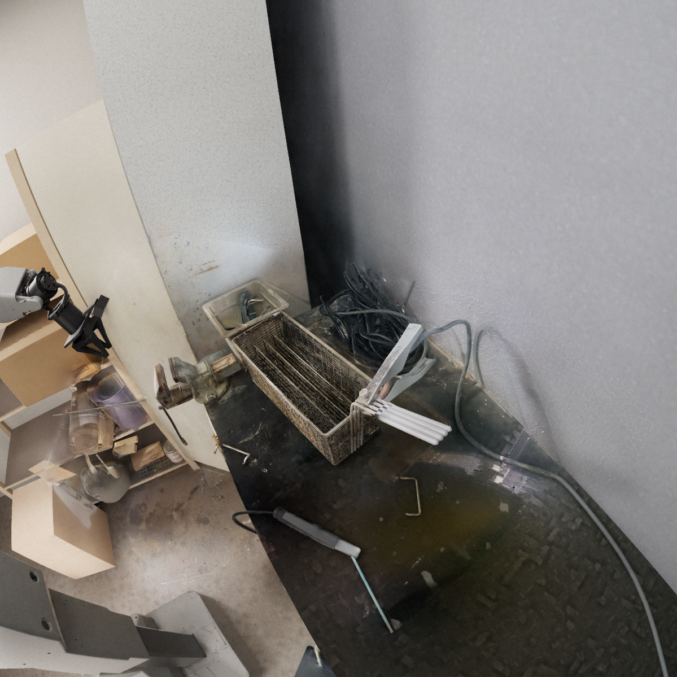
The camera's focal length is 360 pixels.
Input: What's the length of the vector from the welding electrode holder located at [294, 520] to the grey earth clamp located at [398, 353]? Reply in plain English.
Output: Approximately 36.3 centimeters.
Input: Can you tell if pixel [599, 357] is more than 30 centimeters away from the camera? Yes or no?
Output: yes
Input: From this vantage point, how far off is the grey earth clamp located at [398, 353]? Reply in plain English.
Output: 62.6 centimeters, roughly.
